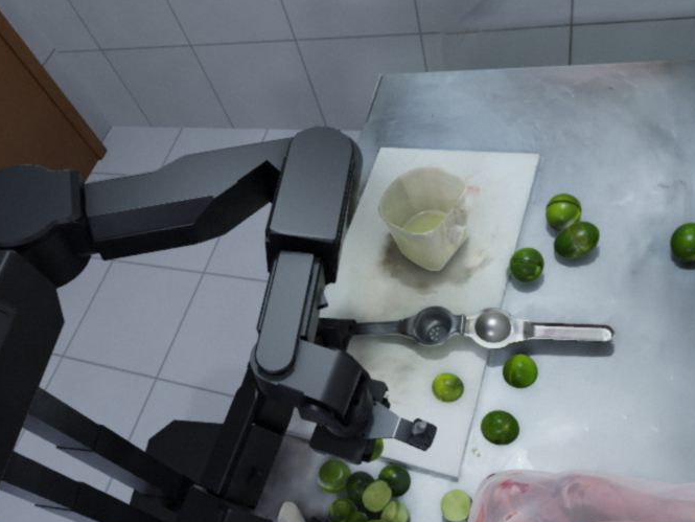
what is distance of point 431,514 to the camera
Measure in millimeters.
832 millimeters.

Determine the distance from the silver metal citrus squeezer at 496,330 to the cream container at 434,236. Measure in millimeters.
Looks like 164 millimeters.

Let me know the depth of the cream container at 434,236. Measure in millimeters.
The cream container at 434,236 sits about 954 millimeters away.

Need depth of the silver metal citrus squeezer at 496,330 from the camera. Measure in millimeters.
Approximately 907 millimeters.

Not the pixel distance, the real one: how far is point 431,514 from point 528,151 (millimeters)?
652 millimeters

